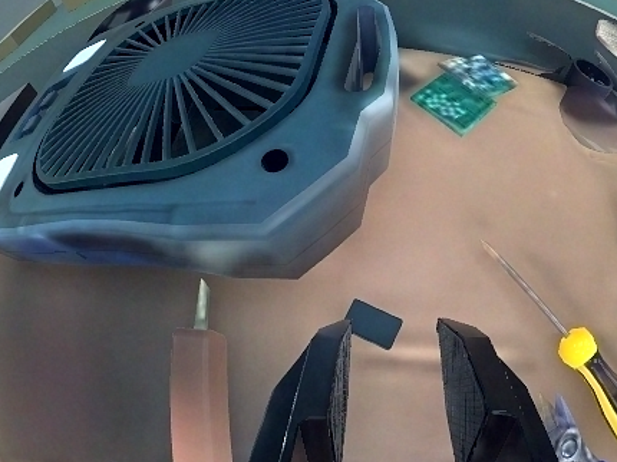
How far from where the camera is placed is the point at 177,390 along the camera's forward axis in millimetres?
99

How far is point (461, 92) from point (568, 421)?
0.586 ft

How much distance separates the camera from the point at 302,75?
11.1 cm

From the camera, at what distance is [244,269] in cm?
11.4

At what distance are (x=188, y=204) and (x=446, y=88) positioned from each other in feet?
0.51

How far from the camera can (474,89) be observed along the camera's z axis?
6.31 inches

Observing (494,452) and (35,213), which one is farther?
(35,213)

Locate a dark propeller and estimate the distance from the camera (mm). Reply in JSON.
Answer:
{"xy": [601, 106], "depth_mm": 137}

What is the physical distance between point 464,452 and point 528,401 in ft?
0.06

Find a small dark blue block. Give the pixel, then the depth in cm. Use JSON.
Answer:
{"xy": [380, 324], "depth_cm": 10.8}

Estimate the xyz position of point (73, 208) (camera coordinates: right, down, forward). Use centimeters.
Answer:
(-9.3, -1.2, 10.4)

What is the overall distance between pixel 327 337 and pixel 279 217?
3.4 cm

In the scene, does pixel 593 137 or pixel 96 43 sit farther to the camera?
pixel 96 43

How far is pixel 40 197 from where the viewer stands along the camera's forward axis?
11.4 centimetres

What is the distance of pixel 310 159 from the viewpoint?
0.09 m

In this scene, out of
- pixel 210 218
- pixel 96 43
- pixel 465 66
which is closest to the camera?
pixel 210 218

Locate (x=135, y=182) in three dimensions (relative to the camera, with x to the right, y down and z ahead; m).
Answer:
(-0.097, -0.029, 0.162)

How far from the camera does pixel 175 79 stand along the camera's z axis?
0.418 feet

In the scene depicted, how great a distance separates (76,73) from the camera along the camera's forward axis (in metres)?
0.17

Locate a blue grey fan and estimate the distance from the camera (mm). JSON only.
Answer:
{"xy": [162, 165], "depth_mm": 101}
